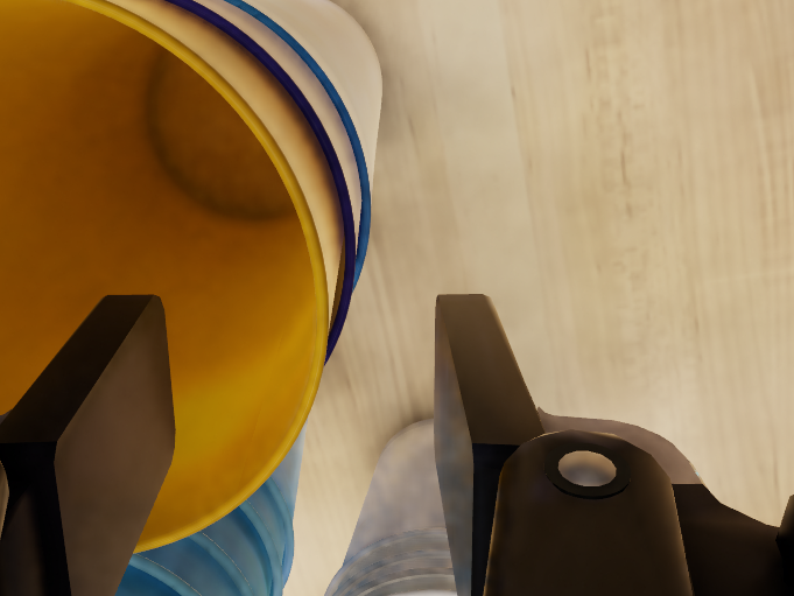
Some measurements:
How far off is the cup at <412, 569> from the hand's fingertips?
[A] 16 cm
[B] 30 cm
[A]
how much do i slide the jaws over and up or down so they're lined up on the violet tumbler at <350, 187>
No need to be exact.
0 cm to the right and 1 cm up
How much higher or lower than the tool line is point <723, 413>, as seen by the wrist camera?
[A] 12 cm up
[B] 12 cm down
[B]
Would the gripper have to move left or right to meet point <723, 413>?
[A] right
[B] left
[A]
You're looking through the wrist camera. How would you move to aim straight at point <335, 140>? No need to be exact.
0 cm to the right and 2 cm up
Move the end effector until it points at point <399, 481> — how far in each direction, sideways and vertical?
[A] 2 cm to the right and 13 cm down
[B] 2 cm to the right and 13 cm up
[A]
